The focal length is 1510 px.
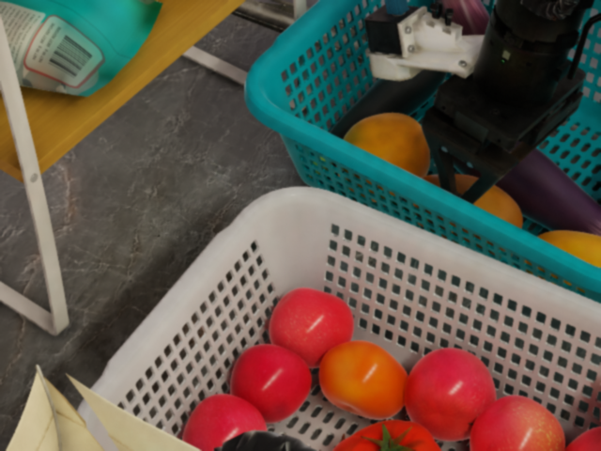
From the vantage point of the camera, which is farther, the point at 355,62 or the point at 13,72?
the point at 355,62

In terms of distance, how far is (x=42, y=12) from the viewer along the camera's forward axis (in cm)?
102.7

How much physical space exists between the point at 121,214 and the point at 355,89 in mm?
214

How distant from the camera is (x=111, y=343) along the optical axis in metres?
1.097

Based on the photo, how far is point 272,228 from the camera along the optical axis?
1.041m

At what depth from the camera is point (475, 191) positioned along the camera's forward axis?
3.425 ft

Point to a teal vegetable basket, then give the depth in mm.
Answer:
[261, 83], 1118 mm

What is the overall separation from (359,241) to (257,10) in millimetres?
338

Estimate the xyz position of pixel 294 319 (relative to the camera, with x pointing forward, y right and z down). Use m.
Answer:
(1.025, -0.004, 0.064)

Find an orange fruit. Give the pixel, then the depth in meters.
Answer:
[365, 366], 0.998 meters

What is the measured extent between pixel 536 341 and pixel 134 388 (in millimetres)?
264

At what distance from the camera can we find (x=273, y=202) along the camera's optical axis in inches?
40.67

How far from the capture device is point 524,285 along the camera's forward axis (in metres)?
0.974

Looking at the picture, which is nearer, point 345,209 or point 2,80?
point 2,80

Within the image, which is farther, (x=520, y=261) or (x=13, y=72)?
(x=520, y=261)

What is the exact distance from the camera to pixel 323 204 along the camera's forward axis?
103.3 centimetres

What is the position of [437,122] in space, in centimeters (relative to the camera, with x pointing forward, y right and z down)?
(101.7, 9.2, -6.9)

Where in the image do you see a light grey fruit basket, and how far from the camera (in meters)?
(282, 213), 1.039 meters

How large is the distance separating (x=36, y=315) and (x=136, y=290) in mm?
76

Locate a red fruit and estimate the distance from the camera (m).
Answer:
[275, 398], 1.004 m

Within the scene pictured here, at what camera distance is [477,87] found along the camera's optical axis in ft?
3.336
